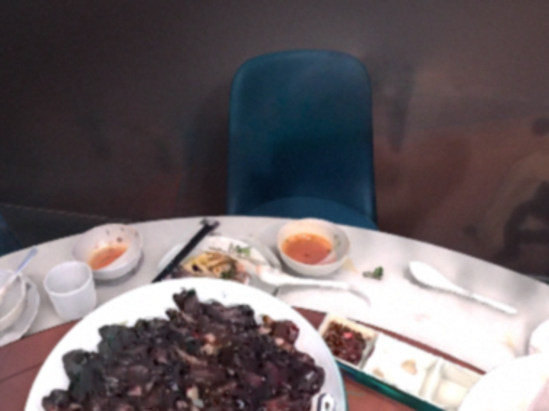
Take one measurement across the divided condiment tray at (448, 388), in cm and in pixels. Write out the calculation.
Actual size ≈ 6.9 cm
Opposite edges: (382, 394), (404, 343)
Size in pixels = √((404 - 382)² + (394 - 343)²) = 56 px
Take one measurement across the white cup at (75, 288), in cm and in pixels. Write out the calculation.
Actual size ≈ 6.5 cm
Opposite edges: (51, 297), (94, 283)
Size in pixels = √((94 - 51)² + (297 - 283)²) = 45 px
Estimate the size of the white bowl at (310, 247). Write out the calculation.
Actual size ≈ 12.1 cm
Opposite edges: (277, 246), (351, 246)
Size in pixels = 351 - 277 = 74 px
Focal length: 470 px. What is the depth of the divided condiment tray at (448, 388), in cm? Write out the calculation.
Depth = focal length × actual size / size in pixels = 470 × 6.9 / 56 = 57.9 cm
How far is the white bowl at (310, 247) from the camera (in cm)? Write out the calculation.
Depth = focal length × actual size / size in pixels = 470 × 12.1 / 74 = 76.9 cm
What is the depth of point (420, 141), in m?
1.51
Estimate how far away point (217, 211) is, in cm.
191.7
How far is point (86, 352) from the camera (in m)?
0.58
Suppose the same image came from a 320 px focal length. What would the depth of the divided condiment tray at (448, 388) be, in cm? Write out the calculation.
Depth = focal length × actual size / size in pixels = 320 × 6.9 / 56 = 39.4 cm
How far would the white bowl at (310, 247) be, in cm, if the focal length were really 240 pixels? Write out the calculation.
Depth = focal length × actual size / size in pixels = 240 × 12.1 / 74 = 39.2 cm
